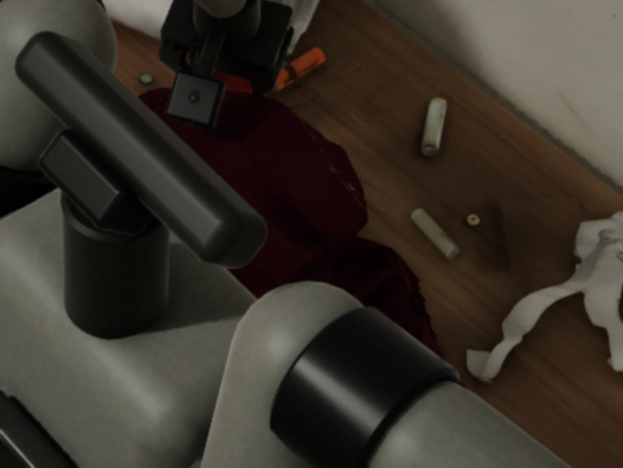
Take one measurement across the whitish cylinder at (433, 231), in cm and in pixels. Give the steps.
True span: about 5.4 cm
Edges: (414, 210), (455, 255)
Span in pixels = sqrt((455 - 414)^2 + (255 - 210)^2) = 61 px
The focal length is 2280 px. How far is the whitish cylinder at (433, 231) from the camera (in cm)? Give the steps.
Distance from the camera = focal length * true span / span in pixels = 2280 * 5.4 / 61 = 201.8 cm
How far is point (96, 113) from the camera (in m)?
1.219
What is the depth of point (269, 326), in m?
1.193
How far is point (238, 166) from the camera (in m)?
1.926
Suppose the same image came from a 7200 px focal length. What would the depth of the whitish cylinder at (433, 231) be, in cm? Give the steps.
Distance from the camera = focal length * true span / span in pixels = 7200 * 5.4 / 61 = 637.4 cm
